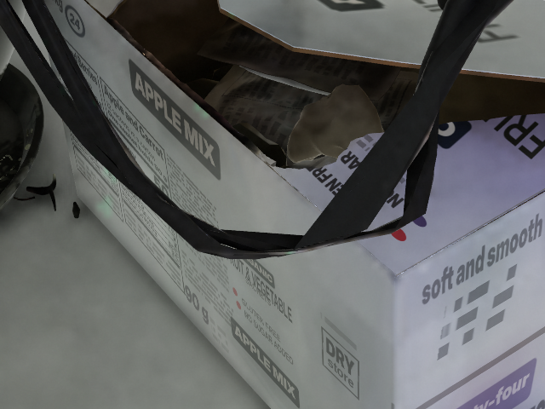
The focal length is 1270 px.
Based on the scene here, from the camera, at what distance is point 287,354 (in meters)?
0.478

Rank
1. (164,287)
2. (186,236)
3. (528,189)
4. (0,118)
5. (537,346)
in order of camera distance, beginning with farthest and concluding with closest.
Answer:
(0,118) > (164,287) > (537,346) > (528,189) > (186,236)

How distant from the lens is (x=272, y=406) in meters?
0.517

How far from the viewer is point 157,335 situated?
1.827ft

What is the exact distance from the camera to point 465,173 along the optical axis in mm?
411

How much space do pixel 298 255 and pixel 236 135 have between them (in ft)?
0.153

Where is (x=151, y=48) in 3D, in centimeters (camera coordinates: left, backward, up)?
(5.8, -60.8, 7.5)

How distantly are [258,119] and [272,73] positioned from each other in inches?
1.77

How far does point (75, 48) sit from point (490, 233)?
221 mm

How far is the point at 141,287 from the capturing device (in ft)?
1.902

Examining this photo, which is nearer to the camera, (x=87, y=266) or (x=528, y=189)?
(x=528, y=189)

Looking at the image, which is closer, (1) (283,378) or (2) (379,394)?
(2) (379,394)

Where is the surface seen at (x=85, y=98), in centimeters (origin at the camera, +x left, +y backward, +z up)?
(3.2, -22.0, 1.8)

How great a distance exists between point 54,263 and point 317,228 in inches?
14.67

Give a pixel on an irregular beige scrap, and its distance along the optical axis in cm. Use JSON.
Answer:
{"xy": [356, 116], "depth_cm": 49.5}

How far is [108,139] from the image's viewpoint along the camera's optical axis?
226mm

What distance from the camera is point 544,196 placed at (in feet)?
1.318

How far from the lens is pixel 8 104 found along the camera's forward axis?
0.686 metres
